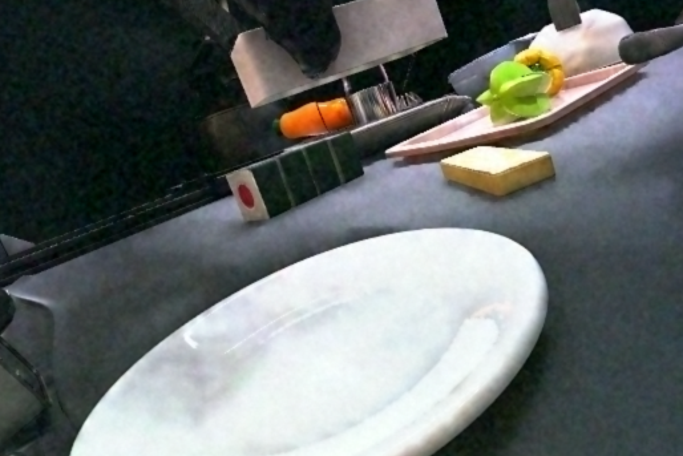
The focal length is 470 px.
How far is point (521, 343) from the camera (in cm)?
7.4
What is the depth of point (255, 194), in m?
0.318
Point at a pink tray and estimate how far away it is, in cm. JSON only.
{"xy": [465, 136], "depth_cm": 31.6}
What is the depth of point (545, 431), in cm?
6.8
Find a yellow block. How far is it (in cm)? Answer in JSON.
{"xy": [496, 170], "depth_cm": 19.1}
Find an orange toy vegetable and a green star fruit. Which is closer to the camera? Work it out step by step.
Orange toy vegetable: at (311, 124), depth ~ 54.2 cm
Green star fruit: at (506, 108), depth ~ 33.9 cm
Comparison: 33.9 < 54.2
Closer: green star fruit
